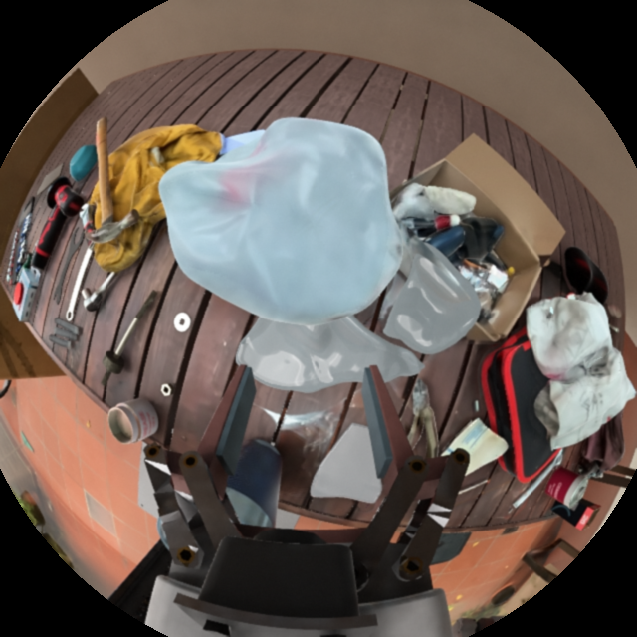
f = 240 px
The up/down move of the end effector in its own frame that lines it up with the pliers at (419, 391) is 102mm down.
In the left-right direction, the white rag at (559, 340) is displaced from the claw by 313mm to the right.
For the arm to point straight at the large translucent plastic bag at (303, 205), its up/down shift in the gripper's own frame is 94mm up.
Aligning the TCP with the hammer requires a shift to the left.
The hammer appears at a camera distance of 217mm.
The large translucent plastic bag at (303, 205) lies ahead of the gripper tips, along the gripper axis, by 39mm.
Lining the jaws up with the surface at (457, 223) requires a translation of 166mm to the right and 87mm up.
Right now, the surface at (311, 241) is 83mm from the gripper tips.
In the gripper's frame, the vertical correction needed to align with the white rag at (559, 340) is 21mm down.
